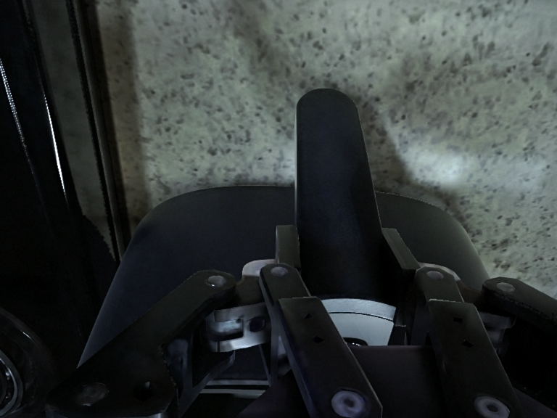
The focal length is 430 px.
Q: Range to pixel (x=38, y=41) (cm)? Round it. Digits only.
A: 19
Q: From this vantage point, how far off is pixel (x=119, y=58) (cm)? Round it. Digits only.
A: 25
Q: How far is pixel (x=442, y=392) from where the picture was taken (cm)? Round it. Digits only.
A: 9
Q: Could you estimate how far pixel (x=202, y=234) is from the camera (cm)? Round it. Digits only.
A: 24
